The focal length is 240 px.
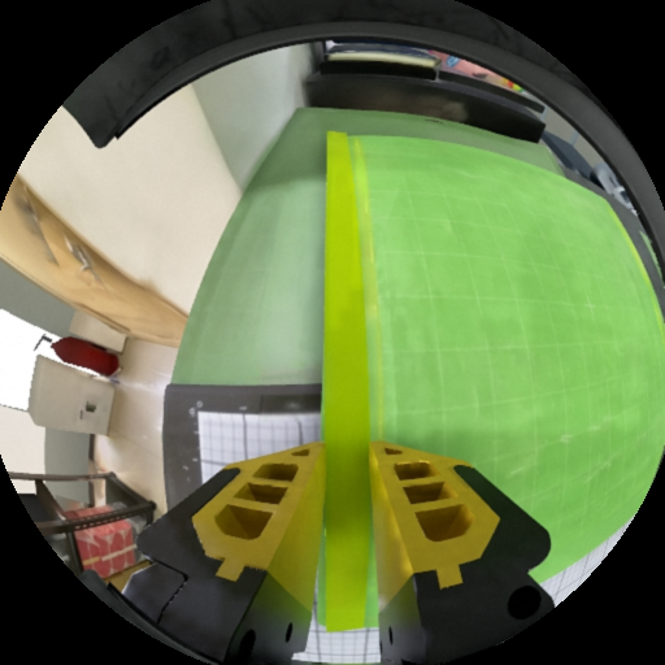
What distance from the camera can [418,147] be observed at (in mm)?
154

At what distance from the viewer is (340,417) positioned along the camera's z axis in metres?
0.09

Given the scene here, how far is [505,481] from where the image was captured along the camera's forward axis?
7.5 cm

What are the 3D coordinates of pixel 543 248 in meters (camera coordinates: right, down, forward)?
(0.142, -0.056, 0.114)

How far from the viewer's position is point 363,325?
0.10 meters

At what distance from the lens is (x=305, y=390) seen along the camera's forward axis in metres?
0.10

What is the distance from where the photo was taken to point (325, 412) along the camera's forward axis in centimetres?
9.0

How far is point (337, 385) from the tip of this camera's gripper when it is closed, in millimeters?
27

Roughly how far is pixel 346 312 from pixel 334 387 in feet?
0.11

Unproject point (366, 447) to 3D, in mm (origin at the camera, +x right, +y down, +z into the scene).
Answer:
(13, 45, 87)

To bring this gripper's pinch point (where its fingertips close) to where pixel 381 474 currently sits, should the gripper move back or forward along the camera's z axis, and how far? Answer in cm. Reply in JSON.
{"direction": "back", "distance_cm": 3.0}

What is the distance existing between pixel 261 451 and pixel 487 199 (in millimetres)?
204

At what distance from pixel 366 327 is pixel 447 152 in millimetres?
177

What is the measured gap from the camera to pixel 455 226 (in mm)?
121

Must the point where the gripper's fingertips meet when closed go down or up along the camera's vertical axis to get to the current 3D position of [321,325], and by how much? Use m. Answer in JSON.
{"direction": "up", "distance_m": 0.049}

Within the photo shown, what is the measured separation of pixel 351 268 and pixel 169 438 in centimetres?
12.8

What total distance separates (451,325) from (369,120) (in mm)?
246

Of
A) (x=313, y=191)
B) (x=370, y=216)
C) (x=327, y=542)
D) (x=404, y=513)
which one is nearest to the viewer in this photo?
(x=404, y=513)

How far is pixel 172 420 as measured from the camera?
0.10 meters

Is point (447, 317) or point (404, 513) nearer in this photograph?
point (404, 513)

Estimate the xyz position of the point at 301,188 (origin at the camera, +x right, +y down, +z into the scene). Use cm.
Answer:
(-2.2, -10.2, 15.1)

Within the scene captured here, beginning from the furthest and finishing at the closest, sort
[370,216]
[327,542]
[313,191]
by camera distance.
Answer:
[313,191] > [370,216] > [327,542]

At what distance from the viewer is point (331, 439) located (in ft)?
0.28

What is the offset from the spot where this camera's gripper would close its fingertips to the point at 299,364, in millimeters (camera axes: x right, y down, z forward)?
(-21, -31, 23)

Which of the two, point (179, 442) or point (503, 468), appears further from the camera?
point (179, 442)

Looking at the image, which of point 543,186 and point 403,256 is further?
point 543,186

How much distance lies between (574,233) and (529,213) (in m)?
0.06
